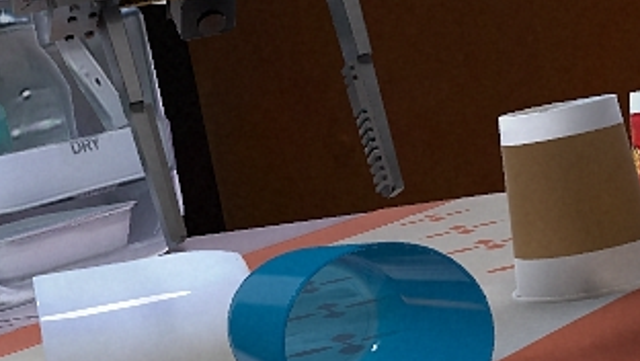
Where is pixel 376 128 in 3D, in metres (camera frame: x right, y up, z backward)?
(0.022, 0.021, -0.603)

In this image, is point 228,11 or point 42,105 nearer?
point 228,11

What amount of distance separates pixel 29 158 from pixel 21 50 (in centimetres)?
13.0

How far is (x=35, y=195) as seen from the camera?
115.3 cm

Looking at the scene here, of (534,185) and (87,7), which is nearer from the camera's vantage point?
(87,7)

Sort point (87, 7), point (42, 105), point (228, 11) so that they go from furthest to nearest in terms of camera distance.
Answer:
point (42, 105)
point (228, 11)
point (87, 7)

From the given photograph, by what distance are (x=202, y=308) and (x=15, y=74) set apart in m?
0.635

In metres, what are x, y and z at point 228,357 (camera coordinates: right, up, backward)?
(-0.039, -0.076, -0.651)

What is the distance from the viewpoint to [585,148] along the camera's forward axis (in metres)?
0.675

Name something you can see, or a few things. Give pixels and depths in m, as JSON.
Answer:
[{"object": "blue plastic cup", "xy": [329, 323], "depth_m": 0.593}, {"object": "white plastic cup", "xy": [115, 343], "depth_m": 0.634}, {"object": "brown paper cup", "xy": [563, 177], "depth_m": 0.676}]

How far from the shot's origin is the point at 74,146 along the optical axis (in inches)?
46.69

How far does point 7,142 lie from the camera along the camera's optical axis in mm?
1187

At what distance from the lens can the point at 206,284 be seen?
647mm

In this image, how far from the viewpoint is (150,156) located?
1.904 ft

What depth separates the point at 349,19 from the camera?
0.608 m

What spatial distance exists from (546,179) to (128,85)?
0.201 metres

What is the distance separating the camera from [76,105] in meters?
1.363

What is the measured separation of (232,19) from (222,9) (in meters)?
0.011
